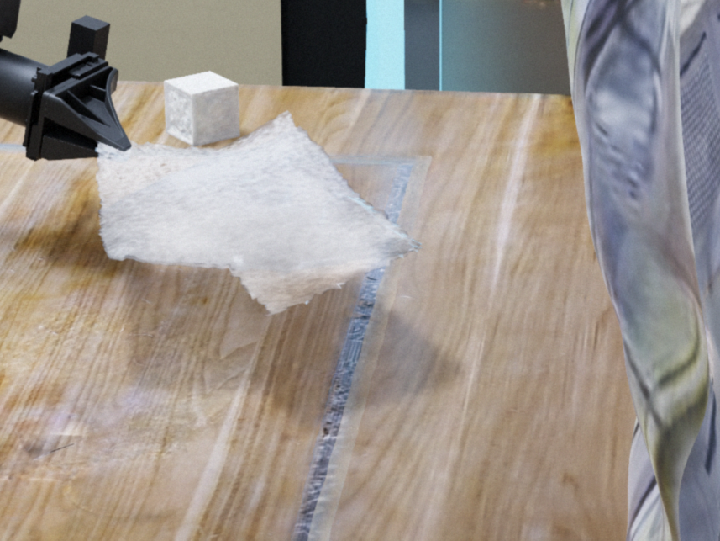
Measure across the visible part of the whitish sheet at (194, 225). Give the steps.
Actual size ≈ 22.0 cm
Edge pixels: (101, 240), (363, 199)
Size in the image = √((363 - 101)² + (240 - 199)²) = 265 px
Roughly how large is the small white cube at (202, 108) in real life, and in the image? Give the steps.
Actual size ≈ 7.4 cm
Edge pixels: (164, 110), (239, 107)
Size in the image = √((239 - 164)² + (110 - 107)²) = 75 px
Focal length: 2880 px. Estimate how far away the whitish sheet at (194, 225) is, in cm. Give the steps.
Distance = focal length · actual size / size in the image = 2880 · 22.0 / 265 = 239.1 cm
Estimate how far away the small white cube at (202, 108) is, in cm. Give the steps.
Distance = focal length · actual size / size in the image = 2880 · 7.4 / 75 = 284.2 cm
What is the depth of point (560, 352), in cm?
226.1
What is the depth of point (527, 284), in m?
2.395
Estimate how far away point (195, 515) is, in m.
2.004
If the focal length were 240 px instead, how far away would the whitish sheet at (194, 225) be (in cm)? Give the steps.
Distance = focal length · actual size / size in the image = 240 · 22.0 / 265 = 19.9 cm
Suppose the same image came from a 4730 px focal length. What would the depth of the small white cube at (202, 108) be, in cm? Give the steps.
Distance = focal length · actual size / size in the image = 4730 · 7.4 / 75 = 466.7 cm
